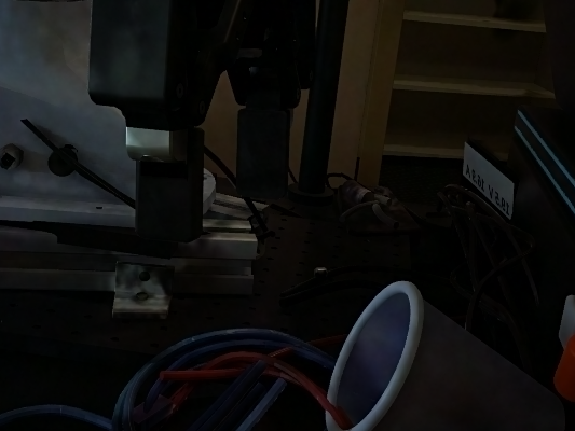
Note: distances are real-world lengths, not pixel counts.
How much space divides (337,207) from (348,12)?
940 mm

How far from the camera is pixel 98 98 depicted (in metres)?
0.27

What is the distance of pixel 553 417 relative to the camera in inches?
18.72

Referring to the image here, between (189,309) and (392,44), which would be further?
(392,44)

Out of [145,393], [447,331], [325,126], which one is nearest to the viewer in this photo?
[447,331]

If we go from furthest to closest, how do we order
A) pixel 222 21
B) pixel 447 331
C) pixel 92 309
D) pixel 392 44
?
1. pixel 392 44
2. pixel 92 309
3. pixel 447 331
4. pixel 222 21

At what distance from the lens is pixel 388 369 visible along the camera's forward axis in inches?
20.34

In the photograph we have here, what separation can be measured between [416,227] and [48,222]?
36.1cm

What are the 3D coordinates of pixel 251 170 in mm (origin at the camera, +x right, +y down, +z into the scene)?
(-15, -19, 390)

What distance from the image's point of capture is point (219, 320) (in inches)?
24.35

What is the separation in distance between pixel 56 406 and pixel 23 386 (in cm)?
5.4

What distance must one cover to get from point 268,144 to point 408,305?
154 millimetres

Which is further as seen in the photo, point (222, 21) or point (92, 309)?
point (92, 309)

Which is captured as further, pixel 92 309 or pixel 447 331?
pixel 92 309

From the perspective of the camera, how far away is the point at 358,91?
1.84 meters

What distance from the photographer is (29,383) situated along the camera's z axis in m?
0.54

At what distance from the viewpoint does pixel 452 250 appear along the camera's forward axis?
84.6 centimetres

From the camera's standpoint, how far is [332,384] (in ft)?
1.66

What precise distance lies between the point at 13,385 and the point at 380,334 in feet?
0.70

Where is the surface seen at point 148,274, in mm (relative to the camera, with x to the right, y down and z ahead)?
(-95, 40, 626)

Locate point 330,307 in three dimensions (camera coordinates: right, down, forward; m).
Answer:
(0.031, 0.066, 0.660)

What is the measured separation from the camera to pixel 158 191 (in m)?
0.30

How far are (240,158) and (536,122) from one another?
0.43 m
